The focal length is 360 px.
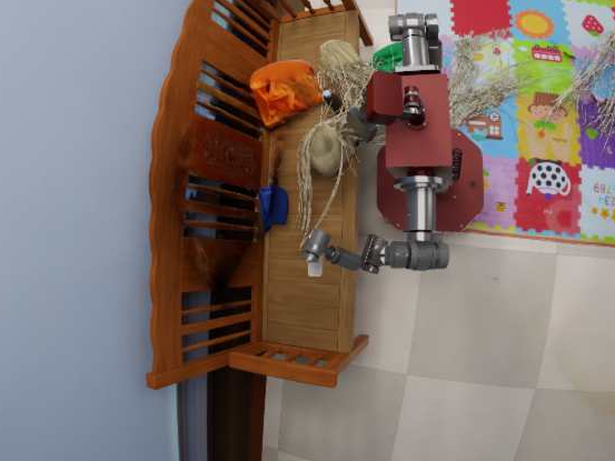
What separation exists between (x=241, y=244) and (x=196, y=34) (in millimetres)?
1009

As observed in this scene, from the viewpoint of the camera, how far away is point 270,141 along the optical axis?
1918 millimetres

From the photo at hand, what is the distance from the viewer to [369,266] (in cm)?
120.7

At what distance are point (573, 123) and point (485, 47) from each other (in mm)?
723

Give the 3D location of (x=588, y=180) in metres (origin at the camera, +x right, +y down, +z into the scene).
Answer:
(1.610, -0.287, 1.610)

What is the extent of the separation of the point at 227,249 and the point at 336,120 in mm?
768

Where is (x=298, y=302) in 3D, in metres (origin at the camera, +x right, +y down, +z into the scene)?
(-0.046, 0.367, 1.805)

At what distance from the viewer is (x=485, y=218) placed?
6.077ft

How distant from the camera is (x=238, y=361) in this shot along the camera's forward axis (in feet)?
5.190

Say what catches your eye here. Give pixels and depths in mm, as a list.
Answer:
- blue cloth bag [275, 206]: 1817 mm
- orange bag [271, 92]: 1749 mm

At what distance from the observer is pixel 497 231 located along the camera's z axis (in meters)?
1.821

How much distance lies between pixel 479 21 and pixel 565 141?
3.107 ft

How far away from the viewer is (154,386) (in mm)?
1214

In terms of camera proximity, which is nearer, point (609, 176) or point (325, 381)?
point (325, 381)

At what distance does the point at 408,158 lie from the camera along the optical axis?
35.06 inches

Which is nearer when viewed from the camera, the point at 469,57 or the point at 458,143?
the point at 458,143

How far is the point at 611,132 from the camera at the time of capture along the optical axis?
1.547m

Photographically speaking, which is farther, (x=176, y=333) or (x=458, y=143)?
(x=458, y=143)
